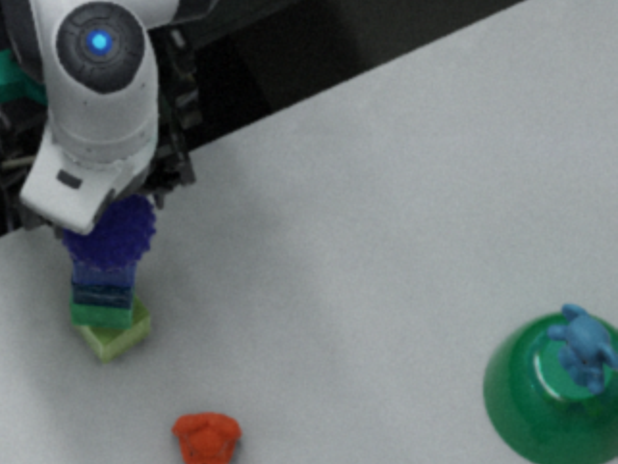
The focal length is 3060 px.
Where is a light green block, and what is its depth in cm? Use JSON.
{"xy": [99, 339], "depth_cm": 282.4}
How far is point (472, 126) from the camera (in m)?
2.945
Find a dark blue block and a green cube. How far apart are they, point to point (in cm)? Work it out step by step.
Dark blue block: at (81, 293), depth ≈ 275.7 cm
Green cube: at (97, 314), depth ≈ 280.0 cm
Gap in the image plane ≈ 2.5 cm
Depth gap = 280.0 - 275.7 = 4.3 cm
Distance = sqrt(gap in the image plane^2 + depth gap^2) = sqrt(2.5^2 + 4.3^2) = 5.0 cm
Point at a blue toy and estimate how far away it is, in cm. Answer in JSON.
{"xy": [593, 343], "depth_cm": 268.5}
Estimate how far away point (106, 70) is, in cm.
230.8
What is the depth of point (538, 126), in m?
2.942
